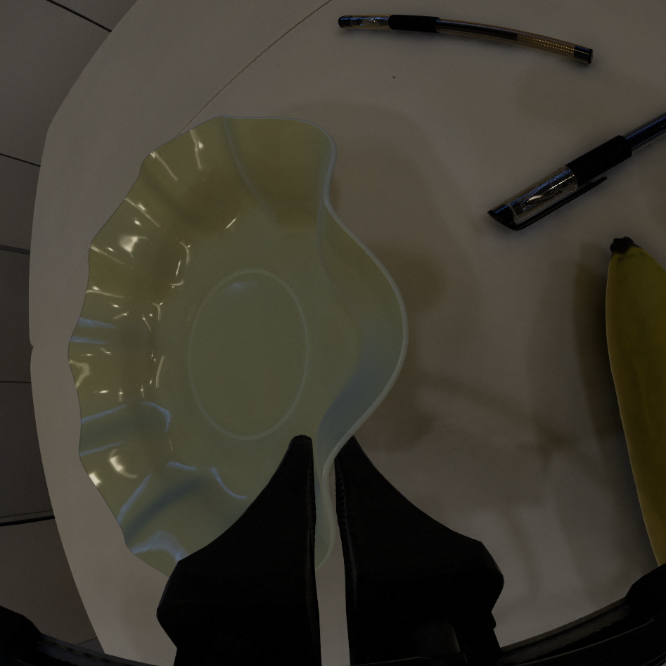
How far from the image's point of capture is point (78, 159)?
40.7 cm

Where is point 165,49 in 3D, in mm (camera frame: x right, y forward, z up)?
(-192, 317, 331)

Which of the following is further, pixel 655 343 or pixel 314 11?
pixel 314 11

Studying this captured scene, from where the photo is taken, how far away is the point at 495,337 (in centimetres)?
13.3

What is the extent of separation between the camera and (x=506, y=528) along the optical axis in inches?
4.79

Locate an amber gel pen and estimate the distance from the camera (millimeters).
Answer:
(431,25), 147 millimeters

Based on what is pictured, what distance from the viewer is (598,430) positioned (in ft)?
0.358

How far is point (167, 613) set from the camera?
4.1 cm

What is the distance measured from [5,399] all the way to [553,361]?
1109 mm

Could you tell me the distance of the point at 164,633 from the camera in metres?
0.225

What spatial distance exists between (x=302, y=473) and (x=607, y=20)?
24.3 centimetres

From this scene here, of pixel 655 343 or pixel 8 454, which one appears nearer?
pixel 655 343

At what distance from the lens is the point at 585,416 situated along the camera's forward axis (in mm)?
113

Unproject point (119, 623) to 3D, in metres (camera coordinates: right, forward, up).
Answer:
(-0.224, 0.267, -0.310)

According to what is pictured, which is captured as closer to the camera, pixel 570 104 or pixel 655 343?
pixel 655 343

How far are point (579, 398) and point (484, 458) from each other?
0.043 m

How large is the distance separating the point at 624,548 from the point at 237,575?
5.61 inches

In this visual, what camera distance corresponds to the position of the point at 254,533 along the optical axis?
0.061m
